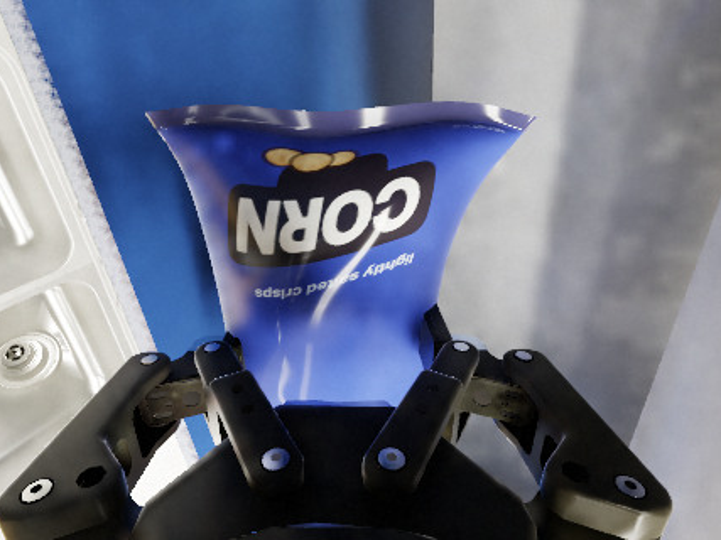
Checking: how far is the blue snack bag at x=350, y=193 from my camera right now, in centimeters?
Roughly 12.5 centimeters
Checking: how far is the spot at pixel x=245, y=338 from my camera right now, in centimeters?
Roughly 14.2 centimeters
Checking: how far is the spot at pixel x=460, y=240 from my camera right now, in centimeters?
Roughly 46.1 centimeters
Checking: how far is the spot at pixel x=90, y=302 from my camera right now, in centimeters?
Roughly 82.6 centimeters
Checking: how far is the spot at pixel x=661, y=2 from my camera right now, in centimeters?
Roughly 29.7 centimeters
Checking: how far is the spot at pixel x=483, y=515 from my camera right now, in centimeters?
Roughly 8.6 centimeters
